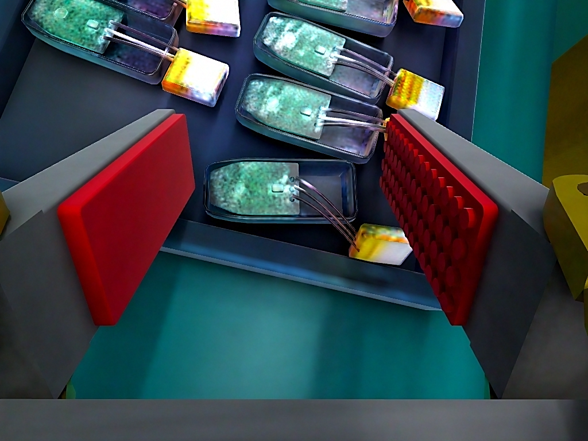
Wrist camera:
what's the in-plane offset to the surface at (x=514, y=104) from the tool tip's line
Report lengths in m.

Right by 0.092 m, up by 0.001 m.

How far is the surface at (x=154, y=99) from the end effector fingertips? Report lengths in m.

0.057 m.

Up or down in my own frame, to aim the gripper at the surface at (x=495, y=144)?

Down.

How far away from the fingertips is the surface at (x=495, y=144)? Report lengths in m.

0.092 m.

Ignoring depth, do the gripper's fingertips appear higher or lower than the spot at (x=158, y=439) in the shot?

Higher.

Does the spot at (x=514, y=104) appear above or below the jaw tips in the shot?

Above.

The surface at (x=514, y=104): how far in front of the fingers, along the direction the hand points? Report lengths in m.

0.055 m.

